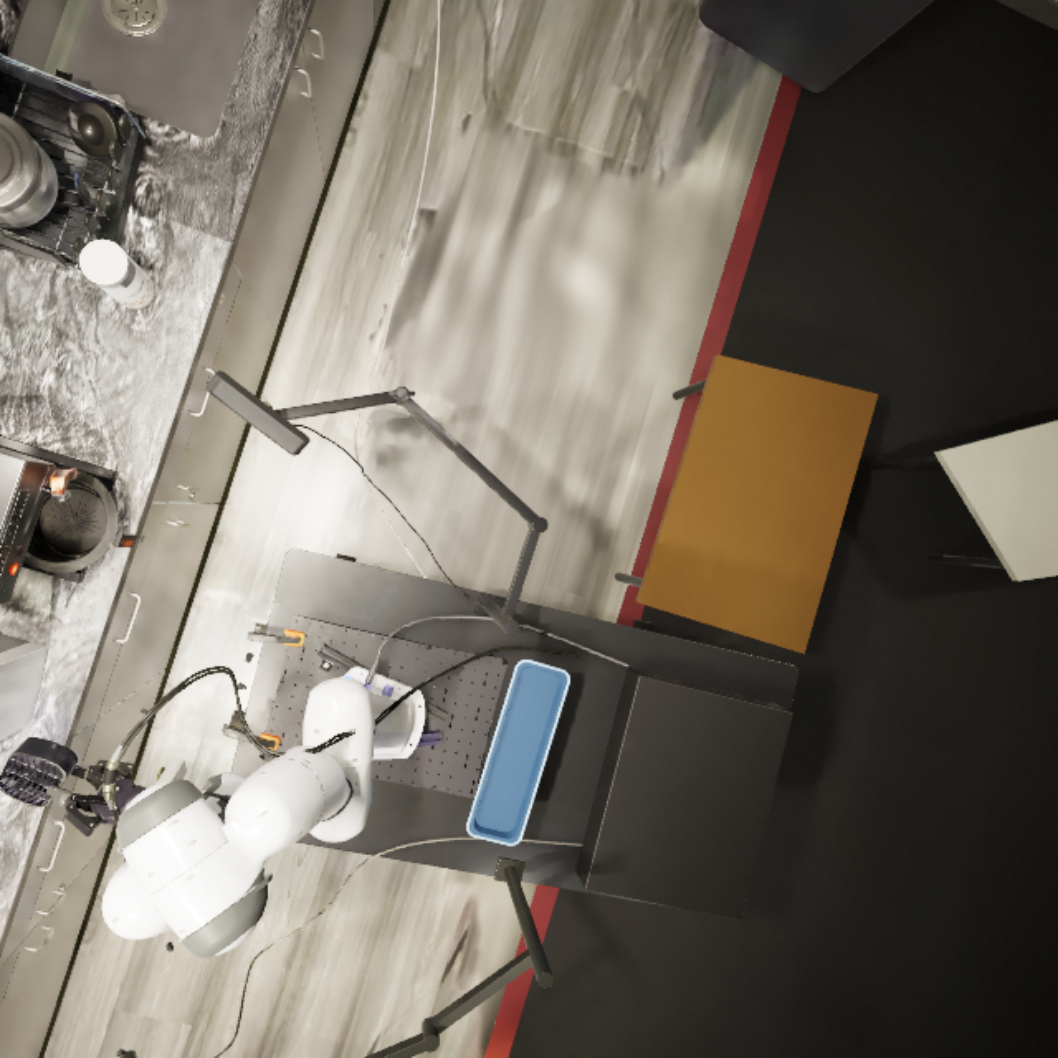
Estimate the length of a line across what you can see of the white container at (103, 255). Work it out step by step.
Actual size ~ 6.9 cm
Edges: (103, 289), (132, 260)
Size in pixels = sqrt((132 - 103)**2 + (289 - 260)**2) = 41 px
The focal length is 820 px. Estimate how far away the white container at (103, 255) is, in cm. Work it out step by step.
Distance = focal length * actual size / size in pixels = 820 * 6.9 / 41 = 138.0 cm
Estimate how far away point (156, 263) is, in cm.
156.9
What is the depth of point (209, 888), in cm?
97.3
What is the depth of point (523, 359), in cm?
252.5
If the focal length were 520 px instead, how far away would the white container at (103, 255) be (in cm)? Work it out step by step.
Distance = focal length * actual size / size in pixels = 520 * 6.9 / 41 = 87.5 cm
